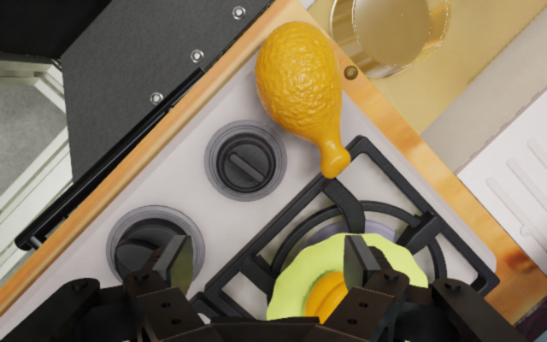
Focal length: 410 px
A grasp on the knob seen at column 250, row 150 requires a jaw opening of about 5 centimetres.
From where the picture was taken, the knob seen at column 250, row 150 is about 25 centimetres away.
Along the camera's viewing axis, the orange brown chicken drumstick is 22 centimetres out.
